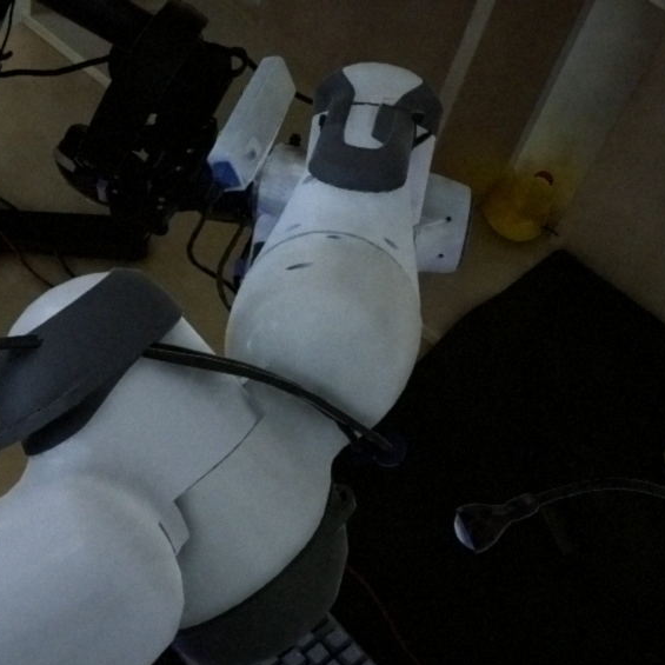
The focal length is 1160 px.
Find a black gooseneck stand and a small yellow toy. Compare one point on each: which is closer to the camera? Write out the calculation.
Black gooseneck stand: at (477, 519), depth ~ 74.0 cm
Small yellow toy: at (518, 223), depth ~ 138.2 cm
Comparison: 74.0 < 138.2
Closer: black gooseneck stand
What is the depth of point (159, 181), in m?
1.039
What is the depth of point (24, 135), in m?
1.411
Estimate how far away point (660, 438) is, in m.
1.249
